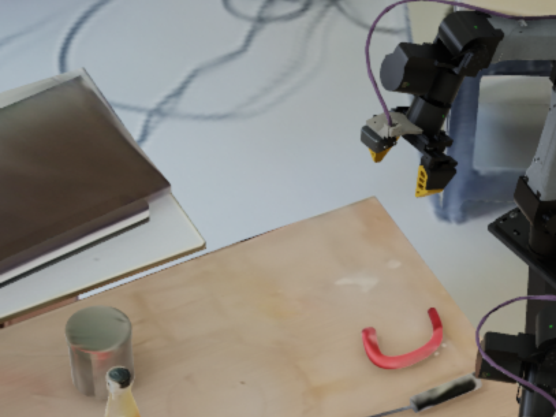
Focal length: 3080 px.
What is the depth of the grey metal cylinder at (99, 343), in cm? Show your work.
Actual span ≈ 14.4 cm
Opposite edges: (97, 305), (102, 399)
Span in the image = sqrt((102 - 97)^2 + (399 - 305)^2) = 94 px
Distance from the camera = focal length * actual span / span in the image = 3080 * 14.4 / 94 = 471.8 cm
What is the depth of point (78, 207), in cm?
503.7
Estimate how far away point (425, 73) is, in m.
4.53
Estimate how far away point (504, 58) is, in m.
4.59
